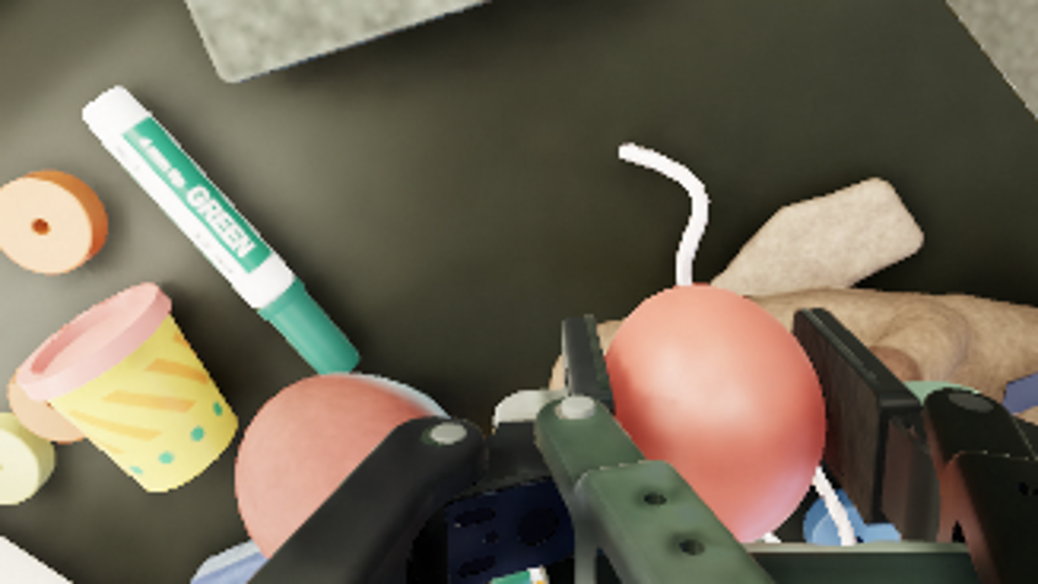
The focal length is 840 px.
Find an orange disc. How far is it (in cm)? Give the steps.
Position in the image: (33, 230)
Opposite edges: (49, 171), (49, 272)
Apparent span = 272 - 171 = 101 px
True span ≈ 3.6 cm
Distance = focal length * true span / apparent span = 840 * 3.6 / 101 = 29.9 cm
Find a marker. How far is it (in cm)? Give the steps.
Position in the image: (144, 141)
Opposite edges: (99, 98), (278, 294)
Apparent span = sqrt((278 - 99)^2 + (294 - 98)^2) = 265 px
True span ≈ 8.4 cm
Distance = focal length * true span / apparent span = 840 * 8.4 / 265 = 26.6 cm
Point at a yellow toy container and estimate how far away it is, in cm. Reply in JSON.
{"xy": [157, 414], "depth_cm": 27.9}
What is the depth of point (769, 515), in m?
0.139
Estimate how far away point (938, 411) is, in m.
0.119
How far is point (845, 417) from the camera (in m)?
0.141
